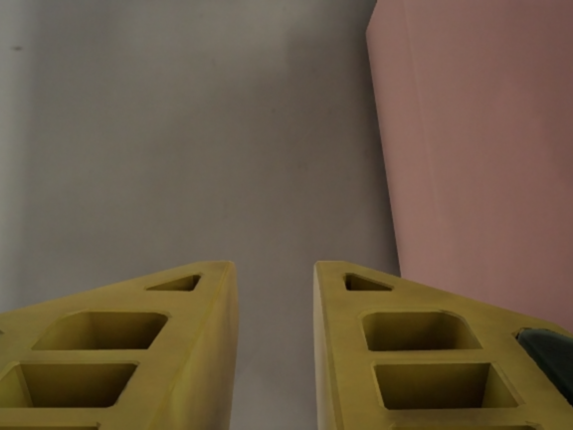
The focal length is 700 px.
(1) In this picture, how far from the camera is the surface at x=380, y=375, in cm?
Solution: About 6.4 centimetres.
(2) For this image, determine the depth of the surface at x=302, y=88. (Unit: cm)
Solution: About 23.0 centimetres.
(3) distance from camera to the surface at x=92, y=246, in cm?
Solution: About 20.5 centimetres.
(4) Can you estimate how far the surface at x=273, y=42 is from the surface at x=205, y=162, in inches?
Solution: About 2.0 inches.
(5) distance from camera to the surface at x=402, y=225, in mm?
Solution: About 202 millimetres.
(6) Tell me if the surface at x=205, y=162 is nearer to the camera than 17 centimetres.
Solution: No.
